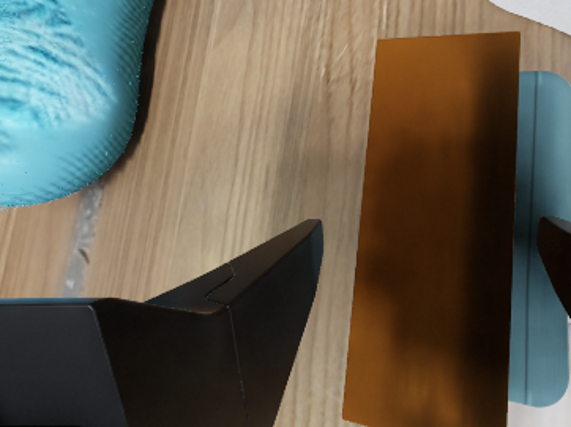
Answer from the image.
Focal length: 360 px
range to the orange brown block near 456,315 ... 3 inches.
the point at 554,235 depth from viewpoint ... 3 inches.
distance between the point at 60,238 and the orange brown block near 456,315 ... 11 inches.
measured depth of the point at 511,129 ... 3 inches.
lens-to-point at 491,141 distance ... 3 inches.
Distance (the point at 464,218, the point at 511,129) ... 1 inch.
